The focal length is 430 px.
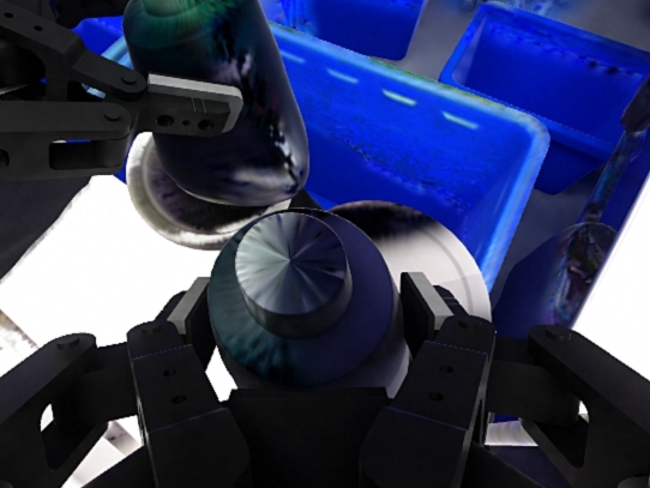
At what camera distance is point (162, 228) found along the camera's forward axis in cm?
28.2

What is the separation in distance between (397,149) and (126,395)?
3.894 feet

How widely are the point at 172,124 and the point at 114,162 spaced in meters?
0.028

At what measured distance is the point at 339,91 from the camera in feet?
3.781

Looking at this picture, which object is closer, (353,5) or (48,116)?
(48,116)

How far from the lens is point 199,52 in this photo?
15.5cm

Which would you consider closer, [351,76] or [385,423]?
[385,423]

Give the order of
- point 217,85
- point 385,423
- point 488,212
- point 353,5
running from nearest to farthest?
point 385,423
point 217,85
point 488,212
point 353,5

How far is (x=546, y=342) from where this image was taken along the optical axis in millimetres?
102

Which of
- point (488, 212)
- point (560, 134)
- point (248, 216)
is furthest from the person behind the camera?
point (560, 134)

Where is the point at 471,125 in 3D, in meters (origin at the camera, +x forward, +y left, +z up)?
(1.040, -0.349, 0.286)

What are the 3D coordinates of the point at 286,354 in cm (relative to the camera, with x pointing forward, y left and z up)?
(11.6, 1.1, -2.9)

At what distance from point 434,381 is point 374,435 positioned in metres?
0.021

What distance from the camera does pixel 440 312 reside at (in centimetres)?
11.9

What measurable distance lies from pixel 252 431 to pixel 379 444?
0.025 m

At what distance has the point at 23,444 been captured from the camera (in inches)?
3.17

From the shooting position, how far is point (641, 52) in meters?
1.463

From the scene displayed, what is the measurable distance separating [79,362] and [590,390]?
106 mm

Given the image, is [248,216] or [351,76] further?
[351,76]

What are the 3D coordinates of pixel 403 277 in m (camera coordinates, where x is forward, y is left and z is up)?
(0.148, -0.026, -0.011)

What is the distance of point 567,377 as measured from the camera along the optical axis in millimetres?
93

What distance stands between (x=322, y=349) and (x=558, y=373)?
0.054 metres

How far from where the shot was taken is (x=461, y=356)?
87 millimetres
